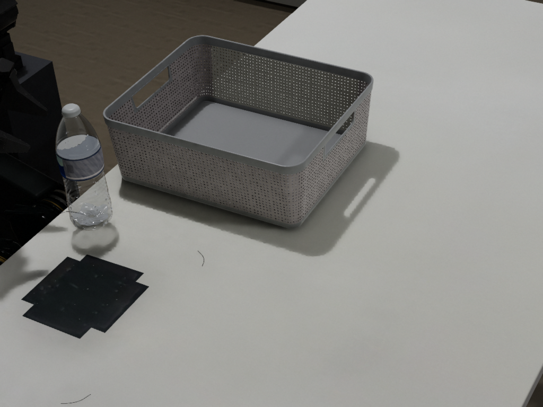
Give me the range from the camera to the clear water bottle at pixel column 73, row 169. 1.51 metres
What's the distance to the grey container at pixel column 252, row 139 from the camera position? 1.76 metres
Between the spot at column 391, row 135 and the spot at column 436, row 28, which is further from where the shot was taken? the spot at column 436, row 28
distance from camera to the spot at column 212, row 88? 1.84 metres
